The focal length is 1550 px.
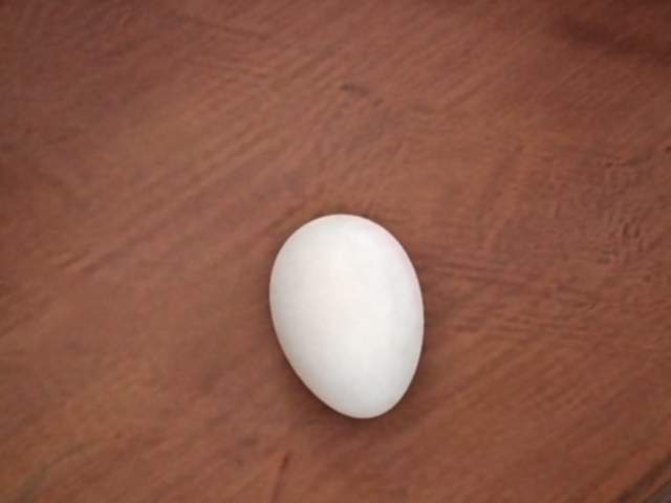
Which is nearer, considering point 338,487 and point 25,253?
point 338,487

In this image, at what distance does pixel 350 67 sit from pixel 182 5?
0.060 meters

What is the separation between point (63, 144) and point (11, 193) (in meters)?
0.023

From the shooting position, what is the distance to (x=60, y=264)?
46.4 cm

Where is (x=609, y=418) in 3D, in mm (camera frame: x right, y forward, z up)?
(78, 440, -48)

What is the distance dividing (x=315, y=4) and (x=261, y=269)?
3.90 inches

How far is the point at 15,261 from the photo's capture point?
46.4 cm

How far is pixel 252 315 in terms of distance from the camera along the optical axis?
1.495ft

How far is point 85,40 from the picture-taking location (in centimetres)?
50.2

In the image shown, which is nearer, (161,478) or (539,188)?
(161,478)

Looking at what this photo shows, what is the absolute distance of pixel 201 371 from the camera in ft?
1.468

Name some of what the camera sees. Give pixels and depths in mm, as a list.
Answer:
- white egg (342,346): 411 mm

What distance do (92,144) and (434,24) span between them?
0.117 meters

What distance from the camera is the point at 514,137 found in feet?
1.587

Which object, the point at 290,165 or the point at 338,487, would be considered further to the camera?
the point at 290,165

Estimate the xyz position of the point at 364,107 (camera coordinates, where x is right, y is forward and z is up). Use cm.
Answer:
(0.9, 48.9, 4.6)

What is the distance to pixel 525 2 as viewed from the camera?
1.667 feet

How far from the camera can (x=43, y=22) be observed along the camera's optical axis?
505 millimetres
